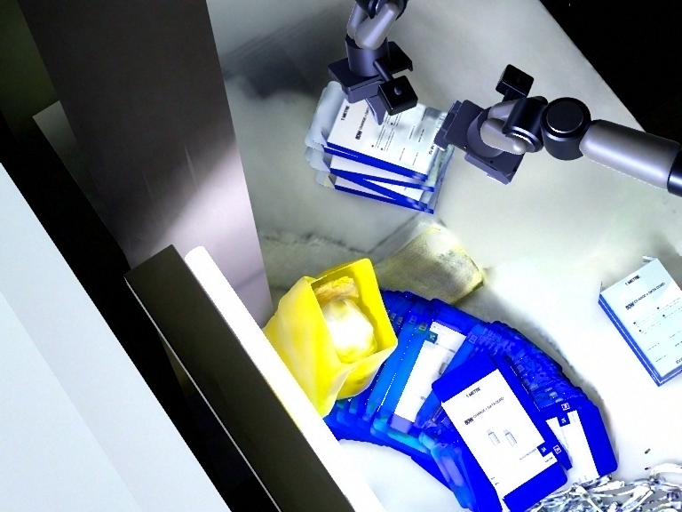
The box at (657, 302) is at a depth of 2.7m.
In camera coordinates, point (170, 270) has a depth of 2.2m.
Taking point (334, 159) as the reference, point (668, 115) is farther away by 0.7m.
